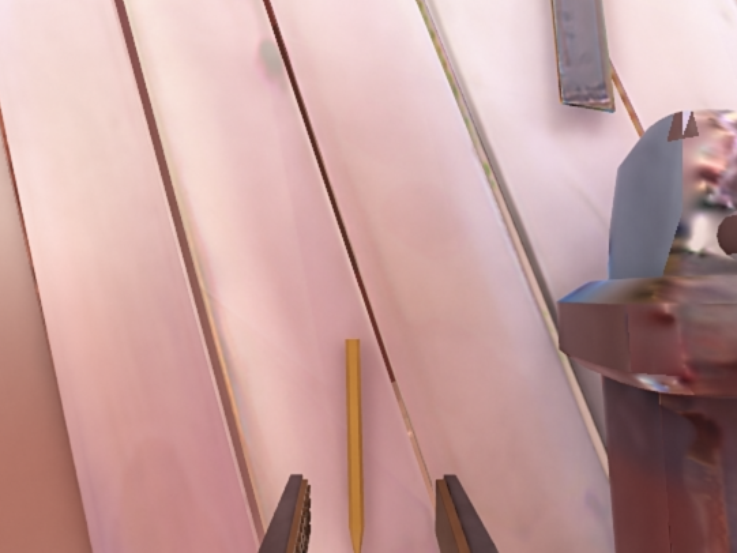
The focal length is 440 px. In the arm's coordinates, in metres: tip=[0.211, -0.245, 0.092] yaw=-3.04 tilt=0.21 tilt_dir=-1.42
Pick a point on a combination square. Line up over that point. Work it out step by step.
Combination square: pixel (583, 12)
Spot straight below the gripper: (371, 475)
Gap right in the picture: about 0.104 m
Gap up in the picture: about 0.212 m
Picture right, in the arm's axes = (cos(yaw), sin(yaw)) = (cos(-3.04), sin(-3.04)) = (-0.995, -0.101)
Picture up, in the arm's axes = (-sin(yaw), cos(yaw)) = (0.101, -0.995)
Move = gap right * picture right + gap up * picture up = 0.104 * (-0.995, -0.101) + 0.212 * (0.101, -0.995) = (-0.082, -0.221) m
Goal = tip + move = (0.211, -0.245) + (-0.082, -0.221) = (0.129, -0.466) m
Length of the move = sqrt((-0.082)^2 + (-0.221)^2) = 0.236 m
Lined up to begin with (within 0.02 m)? 0.236 >= 0.02, so no
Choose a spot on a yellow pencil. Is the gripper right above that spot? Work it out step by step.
Yellow pencil: pixel (357, 529)
Spot straight below the gripper: (371, 475)
Gap right in the picture: about -0.006 m
Gap up in the picture: about -0.018 m
Picture right, in the arm's axes = (cos(yaw), sin(yaw)) = (cos(-3.04), sin(-3.04)) = (-0.995, -0.101)
Picture up, in the arm's axes = (-sin(yaw), cos(yaw)) = (0.101, -0.995)
Move = gap right * picture right + gap up * picture up = -0.006 * (-0.995, -0.101) + (-0.018) * (0.101, -0.995) = (0.004, 0.019) m
Goal = tip + move = (0.211, -0.245) + (0.004, 0.019) = (0.215, -0.226) m
Length of the move = sqrt(0.004^2 + 0.019^2) = 0.019 m
Lined up (within 0.02 m)? 0.019 < 0.02, so yes
